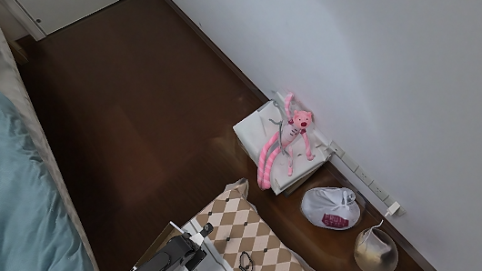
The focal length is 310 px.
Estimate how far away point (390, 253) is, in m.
1.43
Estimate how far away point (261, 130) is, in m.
1.71
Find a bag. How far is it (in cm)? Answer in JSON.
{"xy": [375, 255], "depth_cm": 141.9}
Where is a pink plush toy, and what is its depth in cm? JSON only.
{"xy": [298, 118], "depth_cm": 152.4}
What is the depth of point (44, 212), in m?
1.14
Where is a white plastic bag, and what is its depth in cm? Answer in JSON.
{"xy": [341, 207], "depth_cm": 149.7}
